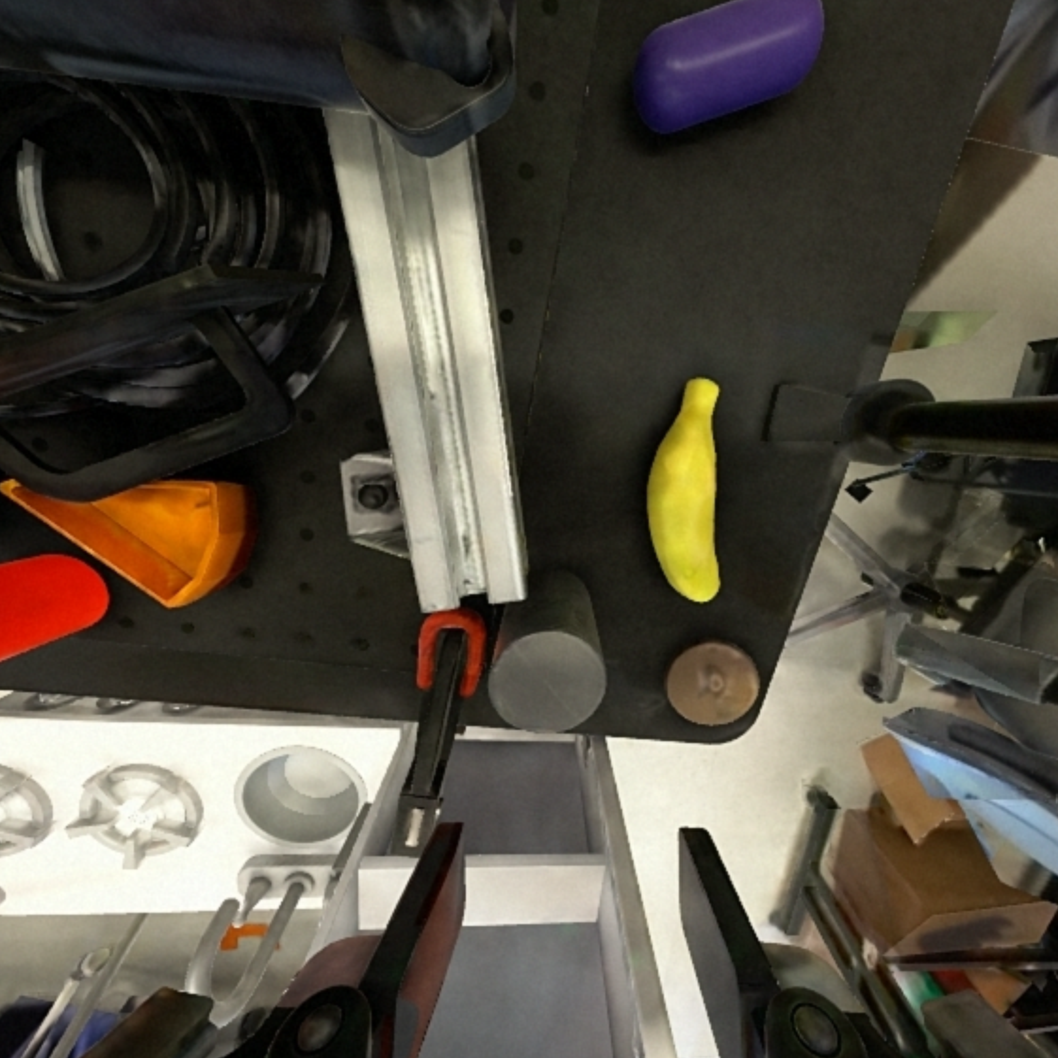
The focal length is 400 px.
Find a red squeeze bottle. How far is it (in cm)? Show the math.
Position in the image: (68, 596)
Endpoints: (12, 562), (44, 642)
Size in pixels = sqrt((44 - 12)**2 + (642 - 562)**2) = 86 px
True size ~ 3.3 cm
Depth = focal length * true size / size in pixels = 400 * 3.3 / 86 = 15.3 cm
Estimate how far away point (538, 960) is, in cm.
37.8
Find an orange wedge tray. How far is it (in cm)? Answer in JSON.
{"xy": [148, 536], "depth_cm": 16.6}
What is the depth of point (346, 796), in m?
0.58
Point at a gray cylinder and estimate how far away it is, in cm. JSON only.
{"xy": [547, 674], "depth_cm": 14.7}
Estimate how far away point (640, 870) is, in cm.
120.6
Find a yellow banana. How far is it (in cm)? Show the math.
Position in the image: (676, 525)
Endpoints: (682, 405), (684, 595)
Size in pixels = sqrt((684 - 682)**2 + (595 - 405)**2) = 190 px
True size ~ 8.6 cm
Depth = focal length * true size / size in pixels = 400 * 8.6 / 190 = 18.1 cm
